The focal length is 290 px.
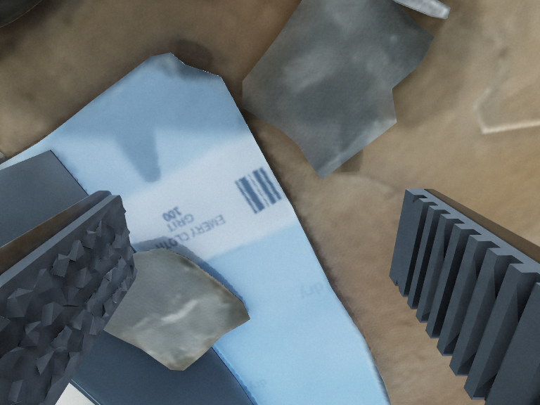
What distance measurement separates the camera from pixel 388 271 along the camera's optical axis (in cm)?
12.9

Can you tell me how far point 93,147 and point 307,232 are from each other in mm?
85

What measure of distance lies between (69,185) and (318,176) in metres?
0.090

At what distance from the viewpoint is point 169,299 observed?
0.390ft

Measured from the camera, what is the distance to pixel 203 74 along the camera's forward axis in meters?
0.086

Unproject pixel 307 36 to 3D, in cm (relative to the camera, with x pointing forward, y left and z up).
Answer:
(9.1, -1.2, 5.2)

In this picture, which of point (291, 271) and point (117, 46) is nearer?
point (117, 46)

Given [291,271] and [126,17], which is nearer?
[126,17]

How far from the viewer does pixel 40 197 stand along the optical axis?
10.5 cm

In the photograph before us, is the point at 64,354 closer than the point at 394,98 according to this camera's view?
Yes

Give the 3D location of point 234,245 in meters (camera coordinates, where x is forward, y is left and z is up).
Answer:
(0.116, 0.014, -0.017)

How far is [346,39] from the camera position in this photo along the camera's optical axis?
0.091 metres

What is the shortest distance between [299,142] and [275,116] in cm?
1.2

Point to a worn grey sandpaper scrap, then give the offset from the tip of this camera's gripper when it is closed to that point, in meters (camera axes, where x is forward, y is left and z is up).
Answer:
(170, 316), offset (0.052, 0.041, -0.039)

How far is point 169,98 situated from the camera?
0.296ft

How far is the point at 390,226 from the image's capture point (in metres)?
0.121

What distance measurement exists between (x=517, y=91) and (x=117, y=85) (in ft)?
0.441

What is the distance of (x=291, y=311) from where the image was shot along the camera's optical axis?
0.127 metres
